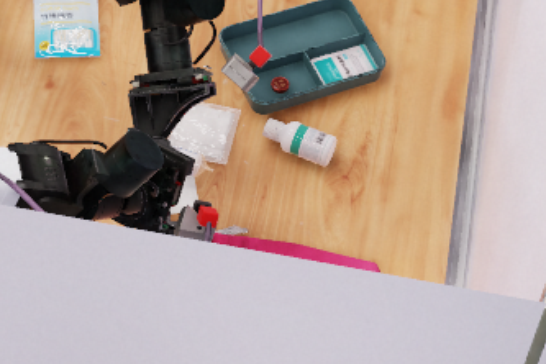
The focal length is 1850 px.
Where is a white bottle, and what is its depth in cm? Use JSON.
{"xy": [289, 141], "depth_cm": 259.0}
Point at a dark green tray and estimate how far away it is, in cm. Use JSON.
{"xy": [299, 35], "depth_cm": 275.6}
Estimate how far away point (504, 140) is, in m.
2.35
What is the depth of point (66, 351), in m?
1.57
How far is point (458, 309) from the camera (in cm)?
144.9
